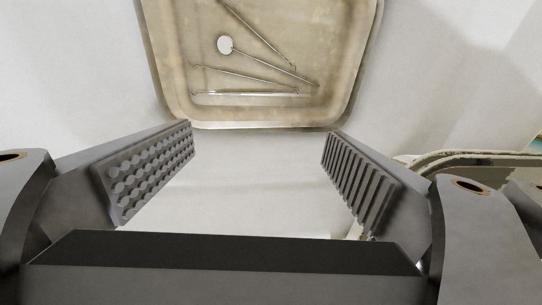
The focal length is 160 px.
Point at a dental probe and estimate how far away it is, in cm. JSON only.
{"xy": [261, 37], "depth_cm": 19.2}
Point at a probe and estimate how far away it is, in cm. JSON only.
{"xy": [252, 91], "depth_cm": 22.1}
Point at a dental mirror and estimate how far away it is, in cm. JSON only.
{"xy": [226, 44], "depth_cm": 18.7}
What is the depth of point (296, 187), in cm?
23.5
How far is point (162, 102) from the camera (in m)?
0.218
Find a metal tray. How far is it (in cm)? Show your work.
Pixel: (325, 55)
Opposite edges: (156, 64), (359, 64)
Span in pixels = 359 - 156 = 203 px
Real span: about 25.9 cm
Distance from the camera = focal length * real span / span in pixels = 160 * 25.9 / 203 = 20.4 cm
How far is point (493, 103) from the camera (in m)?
0.195
